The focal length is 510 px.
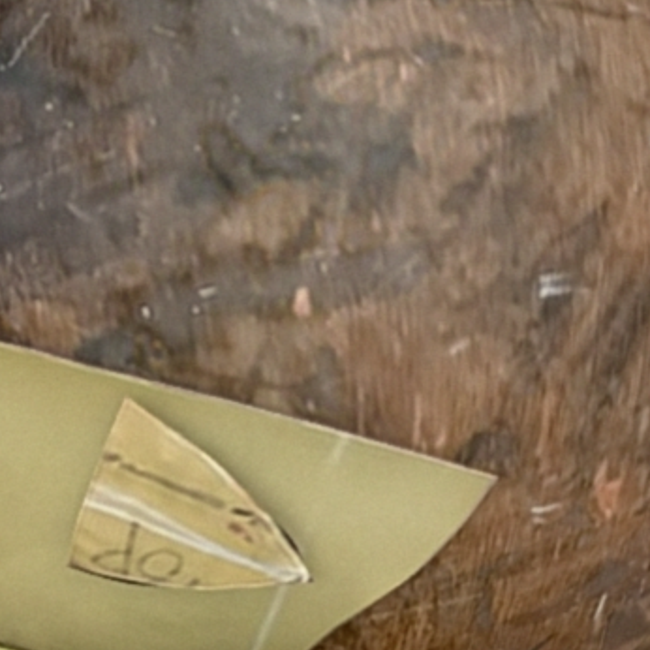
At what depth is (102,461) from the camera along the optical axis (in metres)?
0.114

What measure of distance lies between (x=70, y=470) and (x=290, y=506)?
0.059 meters

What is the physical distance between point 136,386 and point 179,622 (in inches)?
3.03

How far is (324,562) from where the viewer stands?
130mm

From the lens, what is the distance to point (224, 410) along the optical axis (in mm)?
118

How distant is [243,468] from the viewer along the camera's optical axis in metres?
0.122

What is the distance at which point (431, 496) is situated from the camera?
12.9cm

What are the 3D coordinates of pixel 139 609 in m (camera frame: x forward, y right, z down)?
(0.127, -0.054, 0.084)

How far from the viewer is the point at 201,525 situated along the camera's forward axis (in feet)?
0.393

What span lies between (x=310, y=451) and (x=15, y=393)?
0.252 ft

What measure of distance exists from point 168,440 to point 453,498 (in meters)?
0.077

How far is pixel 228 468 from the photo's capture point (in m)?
0.121

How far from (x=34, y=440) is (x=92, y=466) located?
17 mm

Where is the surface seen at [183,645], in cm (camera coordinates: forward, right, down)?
(13.2, -4.3, 9.9)

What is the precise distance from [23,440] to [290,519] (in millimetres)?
74

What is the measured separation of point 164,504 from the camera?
0.386 ft

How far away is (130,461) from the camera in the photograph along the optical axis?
0.114 metres

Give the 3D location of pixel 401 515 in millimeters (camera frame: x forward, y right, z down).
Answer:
(129, 21, 50)
